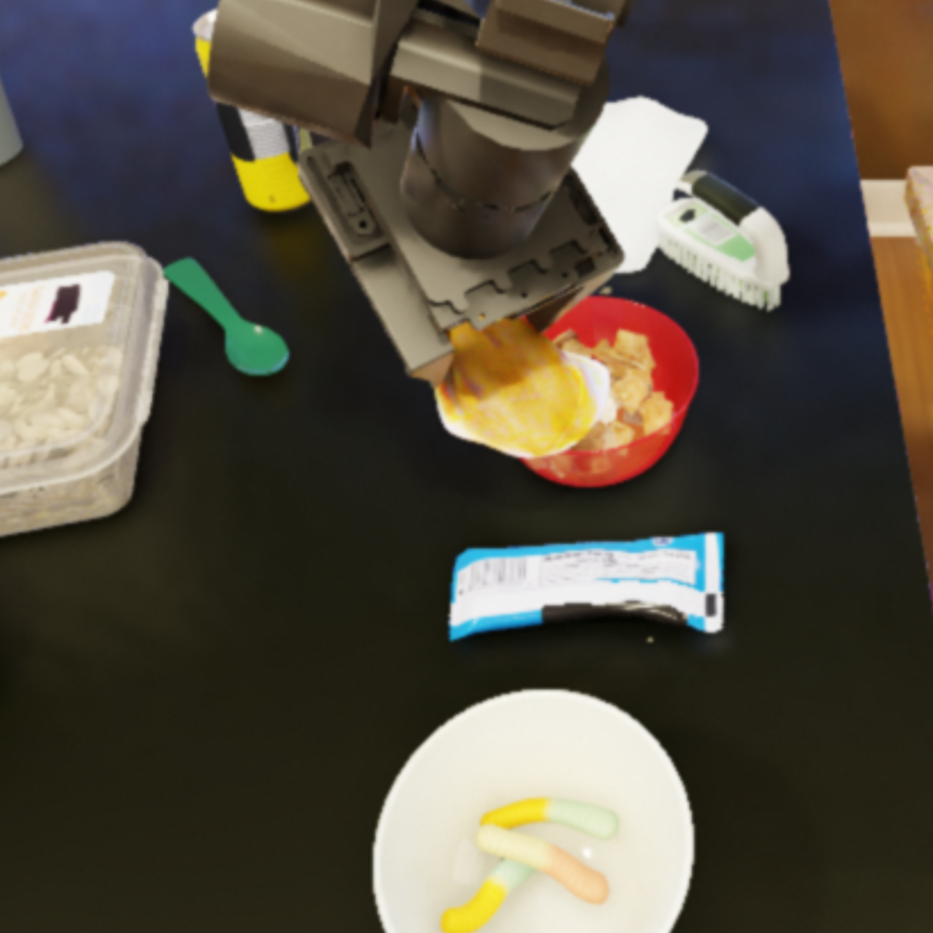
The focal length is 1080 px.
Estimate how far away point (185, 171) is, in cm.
84.3
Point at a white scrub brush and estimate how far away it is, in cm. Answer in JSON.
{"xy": [742, 258], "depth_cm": 68.5}
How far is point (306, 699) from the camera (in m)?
0.504
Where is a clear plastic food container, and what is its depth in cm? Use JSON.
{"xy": [17, 372], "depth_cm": 58.4}
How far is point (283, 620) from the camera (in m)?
0.537
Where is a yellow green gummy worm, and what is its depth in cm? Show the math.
Location: (595, 815)
Edges: (496, 809), (618, 823)
Size in pixels = sqrt((618 - 496)^2 + (823 - 809)^2) = 123 px
Physical size ≈ 5.0 cm
Depth = focal length * physical size / size in pixels = 1080 * 5.0 / 123 = 43.9 cm
